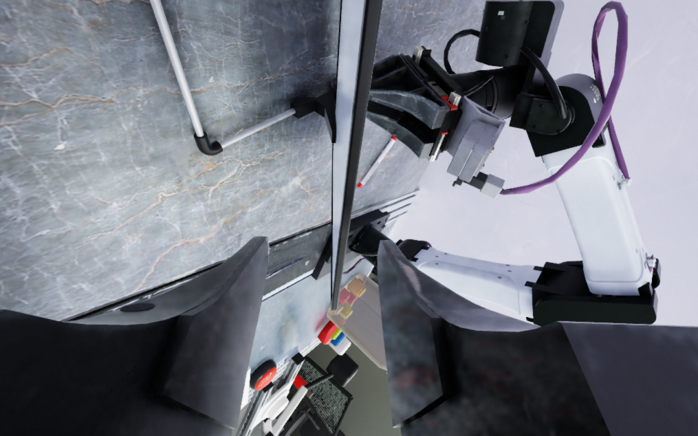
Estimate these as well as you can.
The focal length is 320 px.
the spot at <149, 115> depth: 22.7 cm
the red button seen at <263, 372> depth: 72.0 cm
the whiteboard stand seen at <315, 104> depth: 32.8 cm
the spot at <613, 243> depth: 34.3 cm
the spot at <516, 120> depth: 33.5 cm
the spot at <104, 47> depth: 18.6 cm
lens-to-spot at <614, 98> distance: 23.2 cm
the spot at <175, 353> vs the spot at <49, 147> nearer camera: the spot at <175, 353>
